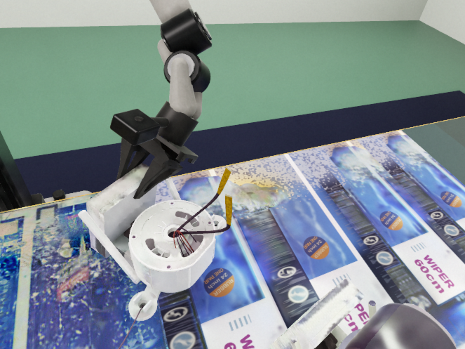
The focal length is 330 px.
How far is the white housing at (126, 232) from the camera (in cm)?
45.9
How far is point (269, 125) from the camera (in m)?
2.207
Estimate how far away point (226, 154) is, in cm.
192.6
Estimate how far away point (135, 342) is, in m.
0.486
